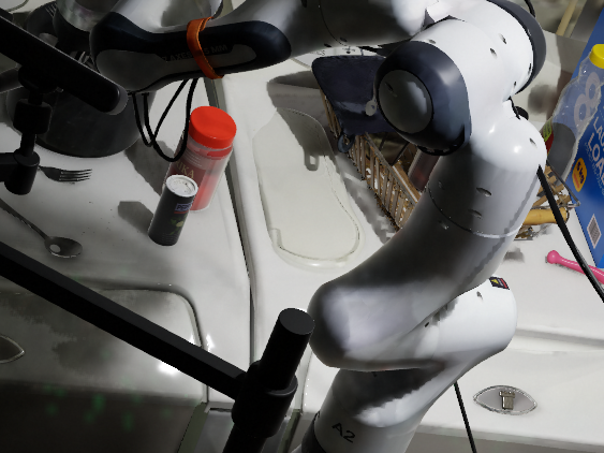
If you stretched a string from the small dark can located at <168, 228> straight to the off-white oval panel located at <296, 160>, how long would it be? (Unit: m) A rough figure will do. 0.3 m.
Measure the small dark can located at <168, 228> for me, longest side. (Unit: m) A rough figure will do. 0.1 m.
